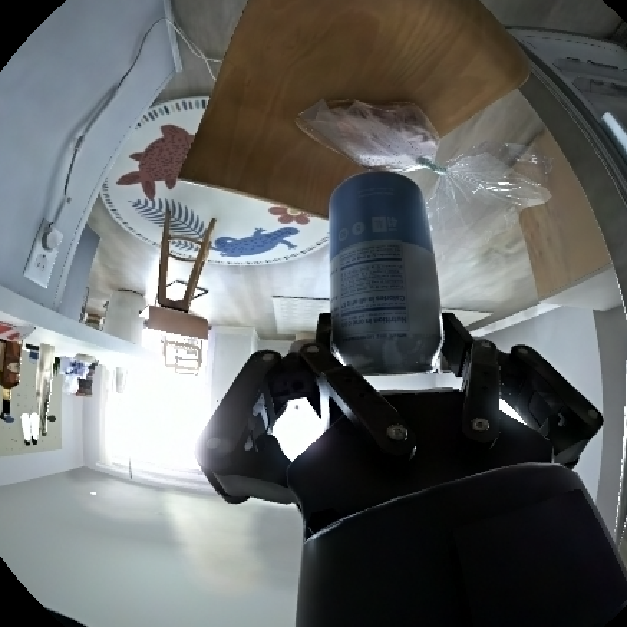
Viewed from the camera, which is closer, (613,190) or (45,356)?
(613,190)

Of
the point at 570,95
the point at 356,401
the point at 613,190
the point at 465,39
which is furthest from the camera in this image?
the point at 570,95

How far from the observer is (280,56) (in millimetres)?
258

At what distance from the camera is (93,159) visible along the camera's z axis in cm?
44.3

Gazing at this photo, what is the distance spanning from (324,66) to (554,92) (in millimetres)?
446

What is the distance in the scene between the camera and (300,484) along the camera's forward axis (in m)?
0.06

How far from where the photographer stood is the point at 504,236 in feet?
5.12

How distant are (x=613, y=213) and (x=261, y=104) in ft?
1.85

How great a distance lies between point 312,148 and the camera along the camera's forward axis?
410mm

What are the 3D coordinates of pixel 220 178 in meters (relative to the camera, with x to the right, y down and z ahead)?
(-0.131, -0.185, 0.349)

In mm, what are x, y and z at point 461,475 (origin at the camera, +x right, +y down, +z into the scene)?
(38, 43, 59)

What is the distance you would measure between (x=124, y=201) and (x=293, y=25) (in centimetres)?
159.5

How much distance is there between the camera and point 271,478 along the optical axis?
0.227 ft

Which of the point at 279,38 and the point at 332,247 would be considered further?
the point at 279,38

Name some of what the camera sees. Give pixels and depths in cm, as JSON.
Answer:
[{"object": "drink can", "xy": [399, 316], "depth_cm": 12.9}, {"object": "plastic bag", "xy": [398, 137], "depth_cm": 30.5}]

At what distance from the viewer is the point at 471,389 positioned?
3.20 inches

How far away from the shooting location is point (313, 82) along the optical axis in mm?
302

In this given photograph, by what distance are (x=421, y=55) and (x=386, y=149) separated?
0.15 metres
